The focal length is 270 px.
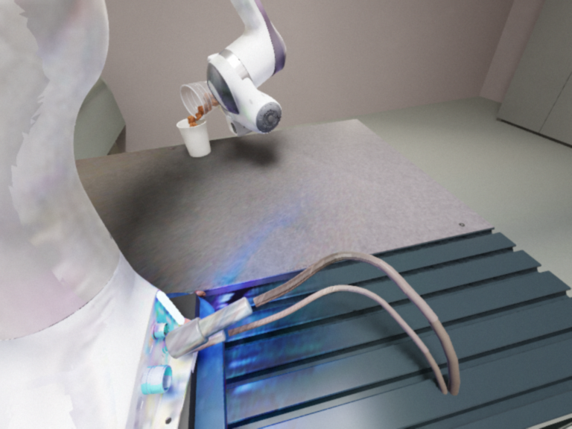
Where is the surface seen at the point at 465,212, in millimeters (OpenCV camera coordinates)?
(350, -4, 523)

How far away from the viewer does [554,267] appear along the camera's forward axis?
1.33 metres

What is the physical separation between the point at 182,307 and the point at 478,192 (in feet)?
6.91

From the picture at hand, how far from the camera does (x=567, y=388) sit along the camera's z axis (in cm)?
30.3

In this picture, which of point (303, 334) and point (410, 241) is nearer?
point (303, 334)

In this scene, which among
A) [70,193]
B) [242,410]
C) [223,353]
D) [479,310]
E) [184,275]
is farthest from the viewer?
[184,275]

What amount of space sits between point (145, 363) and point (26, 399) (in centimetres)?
8.1

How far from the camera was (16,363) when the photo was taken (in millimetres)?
204

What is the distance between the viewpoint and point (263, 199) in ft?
1.97

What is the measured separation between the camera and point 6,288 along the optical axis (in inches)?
6.69

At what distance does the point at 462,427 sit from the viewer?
271mm

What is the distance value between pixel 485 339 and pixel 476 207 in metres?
1.71

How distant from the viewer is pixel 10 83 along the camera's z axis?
0.371 ft

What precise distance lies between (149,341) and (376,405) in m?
0.25

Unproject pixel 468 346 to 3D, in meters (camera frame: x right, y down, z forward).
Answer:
(0.225, 0.163, 0.331)

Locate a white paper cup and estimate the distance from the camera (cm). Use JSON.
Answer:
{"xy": [198, 133], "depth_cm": 74.7}

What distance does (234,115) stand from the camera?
65.4 centimetres

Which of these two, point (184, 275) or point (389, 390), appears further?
point (184, 275)
